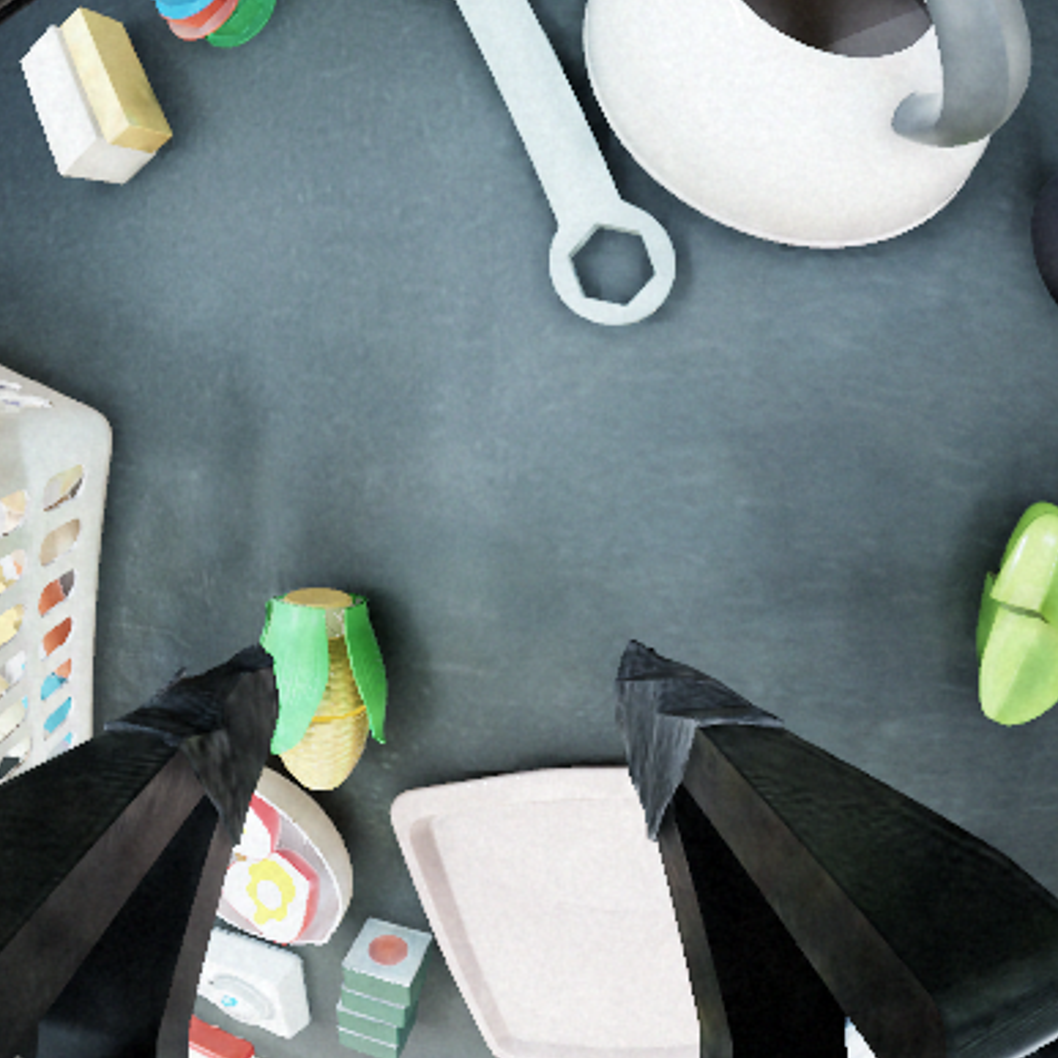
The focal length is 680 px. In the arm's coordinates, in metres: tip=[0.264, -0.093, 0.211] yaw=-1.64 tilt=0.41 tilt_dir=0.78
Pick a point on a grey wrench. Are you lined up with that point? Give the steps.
Grey wrench: pixel (548, 88)
Where the gripper would land: (562, 487)
Offset right in the picture ≈ -0.005 m
Offset up in the picture ≈ 0.129 m
Picture right, in the arm's axes = (cos(yaw), sin(yaw)) = (cos(-1.64), sin(-1.64)) = (-0.069, -0.998)
Picture up, in the arm's axes = (-sin(yaw), cos(yaw)) = (0.998, -0.069)
Move = offset right × picture right + offset up × picture up = -0.005 × (-0.069, -0.998) + 0.129 × (0.998, -0.069) = (0.129, -0.004) m
Goal = tip + move = (0.264, -0.093) + (0.129, -0.004) = (0.393, -0.097) m
Length of the move = √(0.129² + (-0.004)²) = 0.129 m
Lined up (within 0.02 m)? 0.129 ≥ 0.02, so no
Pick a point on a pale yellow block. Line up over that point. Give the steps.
Pale yellow block: pixel (124, 102)
Where the gripper would land: (562, 487)
Offset right in the picture ≈ -0.153 m
Offset up in the picture ≈ 0.145 m
Picture right, in the arm's axes = (cos(yaw), sin(yaw)) = (cos(-1.64), sin(-1.64)) = (-0.069, -0.998)
Picture up, in the arm's axes = (-sin(yaw), cos(yaw)) = (0.998, -0.069)
Move = offset right × picture right + offset up × picture up = -0.153 × (-0.069, -0.998) + 0.145 × (0.998, -0.069) = (0.155, 0.143) m
Goal = tip + move = (0.264, -0.093) + (0.155, 0.143) = (0.419, 0.050) m
Length of the move = √(0.155² + 0.143²) = 0.211 m
Lined up before moving (within 0.02 m)? 0.211 ≥ 0.02, so no
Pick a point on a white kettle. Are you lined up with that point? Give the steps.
White kettle: pixel (892, 36)
Where the gripper would land: (562, 487)
Offset right in the picture ≈ 0.106 m
Offset up in the picture ≈ 0.161 m
Picture right, in the arm's axes = (cos(yaw), sin(yaw)) = (cos(-1.64), sin(-1.64)) = (-0.069, -0.998)
Picture up, in the arm's axes = (-sin(yaw), cos(yaw)) = (0.998, -0.069)
Move = offset right × picture right + offset up × picture up = 0.106 × (-0.069, -0.998) + 0.161 × (0.998, -0.069) = (0.153, -0.117) m
Goal = tip + move = (0.264, -0.093) + (0.153, -0.117) = (0.417, -0.210) m
Length of the move = √(0.153² + (-0.117)²) = 0.193 m
Lined up (within 0.02 m)? 0.193 ≥ 0.02, so no
